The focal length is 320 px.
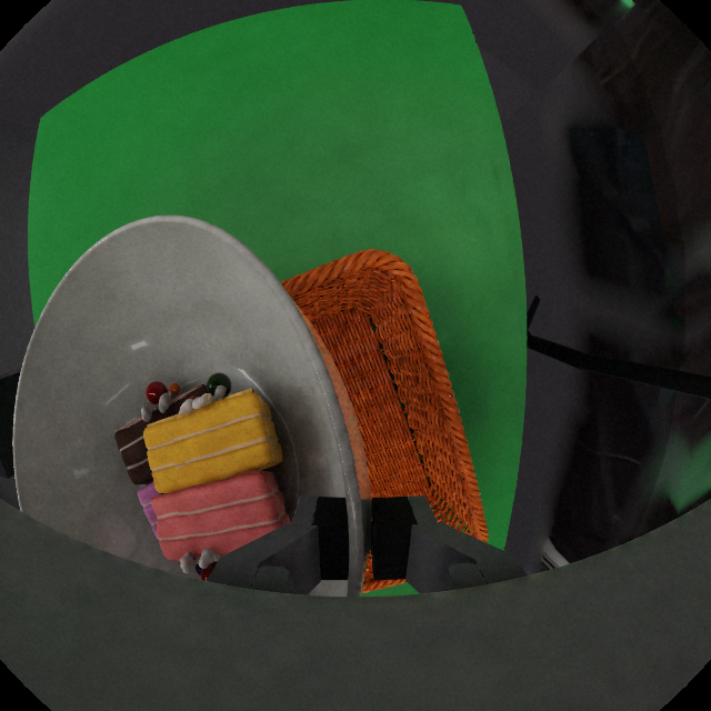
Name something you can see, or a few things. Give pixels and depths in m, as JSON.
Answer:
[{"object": "black stand", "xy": [674, 382], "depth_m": 0.237}]

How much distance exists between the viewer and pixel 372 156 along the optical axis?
10.48 inches

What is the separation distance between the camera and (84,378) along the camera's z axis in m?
0.15

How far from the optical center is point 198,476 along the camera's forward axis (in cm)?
12.4

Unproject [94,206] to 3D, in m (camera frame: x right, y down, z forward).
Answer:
(-0.311, -0.178, 0.266)

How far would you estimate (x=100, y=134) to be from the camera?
0.24 m

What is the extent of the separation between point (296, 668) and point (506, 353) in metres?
0.33

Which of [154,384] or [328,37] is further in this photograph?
[328,37]

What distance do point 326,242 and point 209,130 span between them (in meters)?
0.18

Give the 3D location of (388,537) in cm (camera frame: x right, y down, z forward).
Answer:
(0.8, 4.2, 6.6)

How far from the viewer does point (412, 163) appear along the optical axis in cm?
26.8

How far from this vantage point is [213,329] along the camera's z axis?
16.0 cm

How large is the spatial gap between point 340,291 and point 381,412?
131 mm

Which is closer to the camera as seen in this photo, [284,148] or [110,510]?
[110,510]

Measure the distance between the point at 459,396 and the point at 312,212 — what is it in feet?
0.76

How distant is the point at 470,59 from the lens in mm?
236

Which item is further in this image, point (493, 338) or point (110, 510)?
point (493, 338)

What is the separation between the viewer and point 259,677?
0.02 meters
